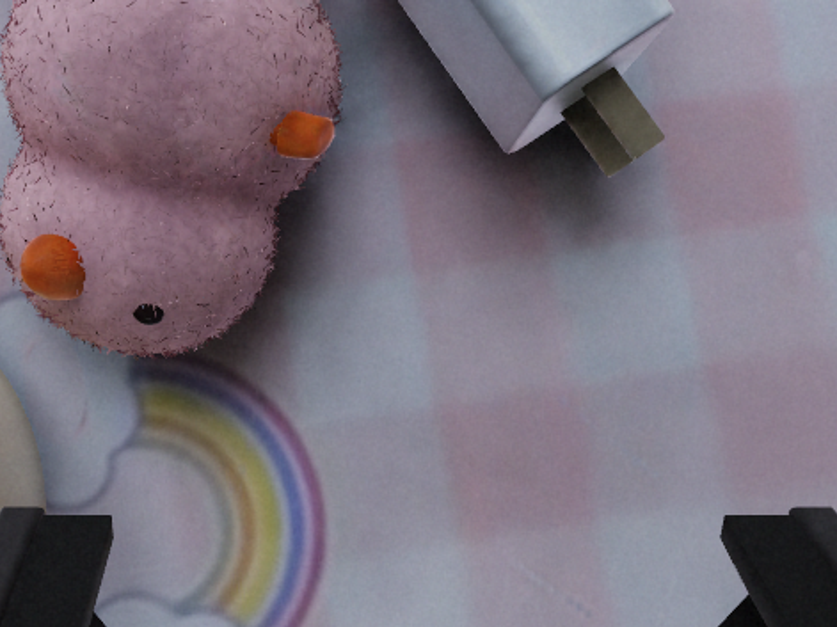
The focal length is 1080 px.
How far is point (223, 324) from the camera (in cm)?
18.1
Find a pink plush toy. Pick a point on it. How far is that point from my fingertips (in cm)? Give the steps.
Where the fingertips would meet: pixel (407, 545), depth ≈ 13.1 cm
Pink plush toy: pixel (182, 126), depth ≈ 15.9 cm
Forward = object depth − fingertip depth = 15.9 − 13.1 = 2.8 cm
Right of the fingertips ≈ -3.1 cm
Down from the fingertips ≈ -5.6 cm
Total distance = √(forward² + right² + down²) = √(2.8² + (-3.1)² + (-5.6)²) = 7.0 cm
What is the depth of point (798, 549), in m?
0.11
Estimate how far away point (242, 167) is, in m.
0.17
